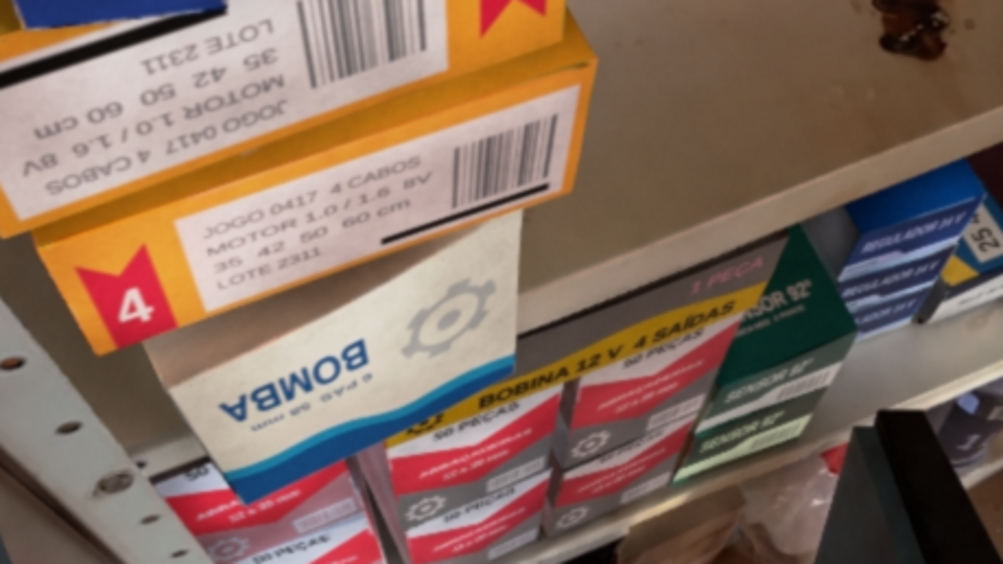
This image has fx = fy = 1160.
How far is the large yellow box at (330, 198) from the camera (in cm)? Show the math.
Actual size ~ 13.9 cm
Endpoints: (67, 307), (591, 90)
Size in the image = sqrt((591 - 67)**2 + (307 - 90)**2) = 567 px
Depth = focal length * actual size / size in the image = 1160 * 13.9 / 567 = 28.4 cm
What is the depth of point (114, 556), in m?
0.502
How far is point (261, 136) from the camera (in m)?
0.263
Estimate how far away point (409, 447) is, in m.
0.560
